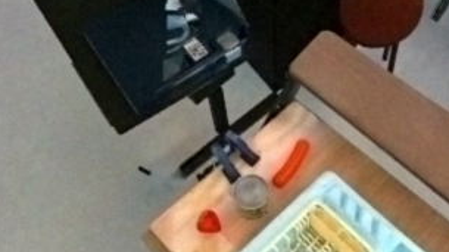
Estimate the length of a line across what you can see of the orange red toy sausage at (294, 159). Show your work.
Real span ≈ 10.7 cm
Edges: (276, 187), (307, 141)
Span in the image = √((307 − 276)² + (187 − 141)²) = 55 px
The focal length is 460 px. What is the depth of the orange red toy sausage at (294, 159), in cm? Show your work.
Distance from the camera = focal length × real span / span in the image = 460 × 10.7 / 55 = 89.5 cm
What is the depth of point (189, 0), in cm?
118.0
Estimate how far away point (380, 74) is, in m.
0.868
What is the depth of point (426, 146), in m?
0.789
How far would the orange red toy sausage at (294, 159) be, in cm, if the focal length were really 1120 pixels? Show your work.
Distance from the camera = focal length × real span / span in the image = 1120 × 10.7 / 55 = 217.9 cm
